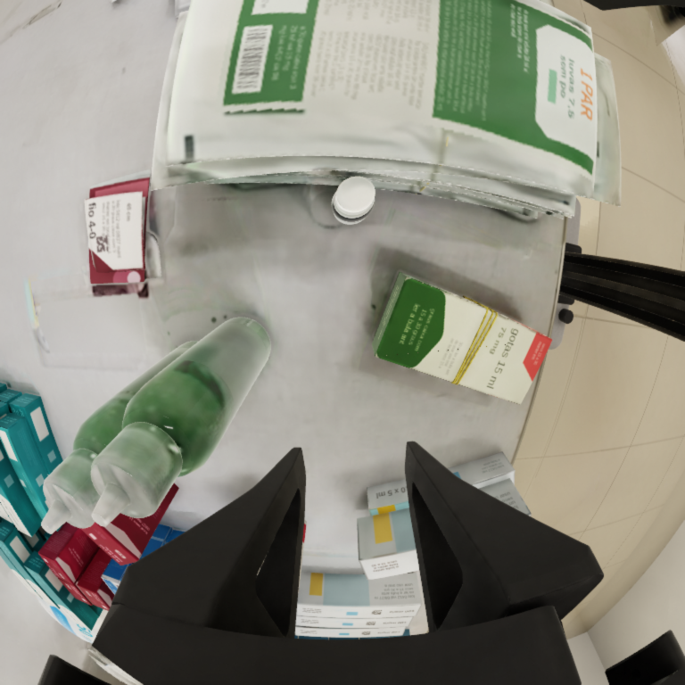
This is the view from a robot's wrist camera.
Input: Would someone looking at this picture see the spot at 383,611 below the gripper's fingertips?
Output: yes
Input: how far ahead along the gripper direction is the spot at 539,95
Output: 2.8 in
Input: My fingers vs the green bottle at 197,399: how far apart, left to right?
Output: 2.5 in to the left
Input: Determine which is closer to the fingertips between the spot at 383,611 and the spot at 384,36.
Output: the spot at 384,36
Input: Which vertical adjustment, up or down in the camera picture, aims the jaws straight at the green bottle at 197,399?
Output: up
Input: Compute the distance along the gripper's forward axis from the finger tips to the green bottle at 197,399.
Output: 0.8 in
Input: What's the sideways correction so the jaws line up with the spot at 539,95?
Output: 3.8 in to the right
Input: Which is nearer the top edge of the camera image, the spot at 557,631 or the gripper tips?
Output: the gripper tips
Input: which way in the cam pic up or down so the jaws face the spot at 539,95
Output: up
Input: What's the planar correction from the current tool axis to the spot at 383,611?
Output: 1.7 in to the right; 12.5 in down
